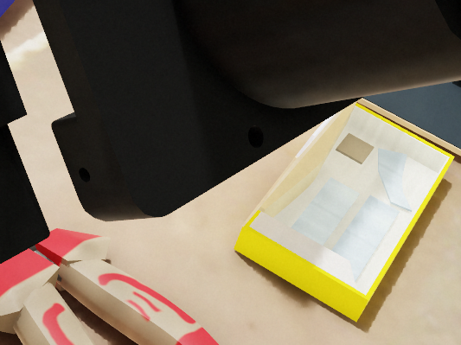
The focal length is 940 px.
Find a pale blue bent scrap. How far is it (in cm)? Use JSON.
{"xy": [395, 160], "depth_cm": 44.5}
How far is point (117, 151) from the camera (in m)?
0.14
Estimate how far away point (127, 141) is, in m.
0.14
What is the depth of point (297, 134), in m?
0.18
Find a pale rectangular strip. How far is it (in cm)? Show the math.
Location: (336, 206)
Opposite edges: (311, 200), (339, 221)
Apparent size = √((339 − 311)² + (221 − 200)²) = 35 px
Actual size ≈ 1.5 cm
Depth = focal length × actual size ÷ apparent size = 940 × 1.5 ÷ 35 = 40.3 cm
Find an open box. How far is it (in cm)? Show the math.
Location: (293, 258)
Opposite edges: (286, 168), (405, 239)
Apparent size = √((405 − 286)² + (239 − 168)²) = 139 px
Actual size ≈ 5.8 cm
Depth = focal length × actual size ÷ apparent size = 940 × 5.8 ÷ 139 = 39.2 cm
